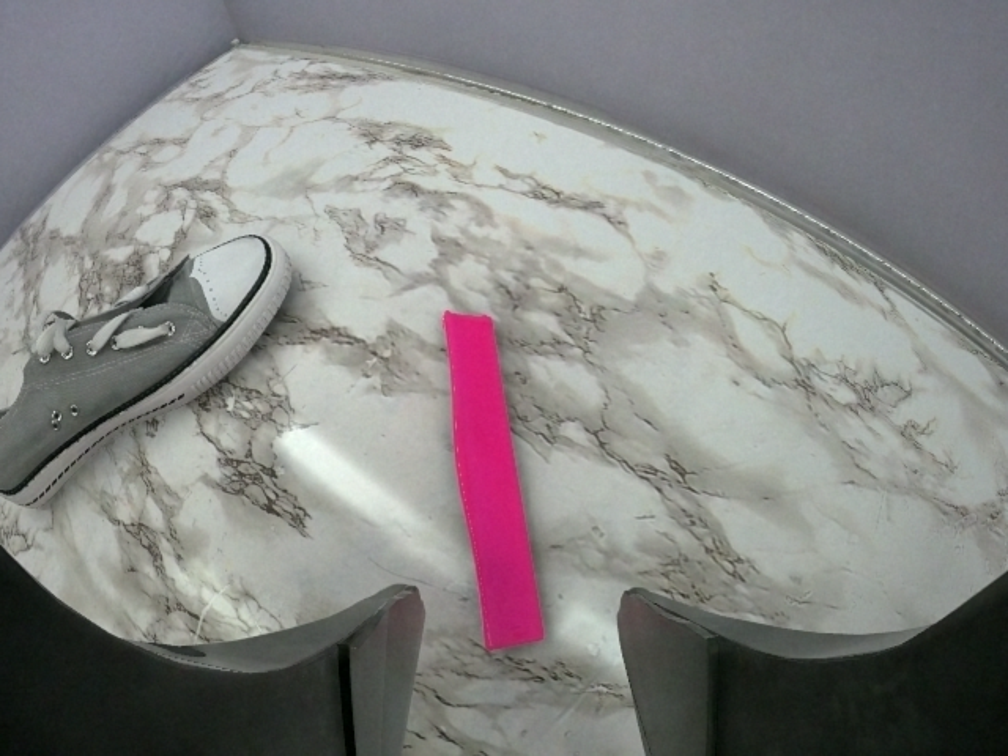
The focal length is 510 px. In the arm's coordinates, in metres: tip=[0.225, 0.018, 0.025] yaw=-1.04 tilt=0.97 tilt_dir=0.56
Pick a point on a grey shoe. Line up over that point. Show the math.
Grey shoe: at (249, 279)
Spot straight below the gripper: (522, 605)
Offset right in the picture ≈ -0.146 m
Offset up in the picture ≈ 0.158 m
Picture right, in the arm's axes = (cos(yaw), sin(yaw)) = (cos(-1.04), sin(-1.04)) = (0.506, -0.862)
Picture up, in the arm's axes = (-sin(yaw), cos(yaw)) = (0.862, 0.506)
Move = offset right × picture right + offset up × picture up = -0.146 × (0.506, -0.862) + 0.158 × (0.862, 0.506) = (0.062, 0.206) m
Goal = tip + move = (0.225, 0.018) + (0.062, 0.206) = (0.287, 0.224) m
Distance to move = √(0.062² + 0.206²) = 0.215 m
Lined up before moving (within 0.02 m)? 0.215 ≥ 0.02, so no
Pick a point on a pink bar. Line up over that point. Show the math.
Pink bar: at (487, 492)
Spot straight below the gripper: (522, 605)
Offset right in the picture ≈ -0.015 m
Offset up in the picture ≈ 0.048 m
Picture right, in the arm's axes = (cos(yaw), sin(yaw)) = (cos(-1.04), sin(-1.04)) = (0.506, -0.862)
Picture up, in the arm's axes = (-sin(yaw), cos(yaw)) = (0.862, 0.506)
Move = offset right × picture right + offset up × picture up = -0.015 × (0.506, -0.862) + 0.048 × (0.862, 0.506) = (0.034, 0.037) m
Goal = tip + move = (0.225, 0.018) + (0.034, 0.037) = (0.259, 0.055) m
Distance to move = √(0.034² + 0.037²) = 0.050 m
Lined up before moving (within 0.02 m)? 0.050 ≥ 0.02, so no
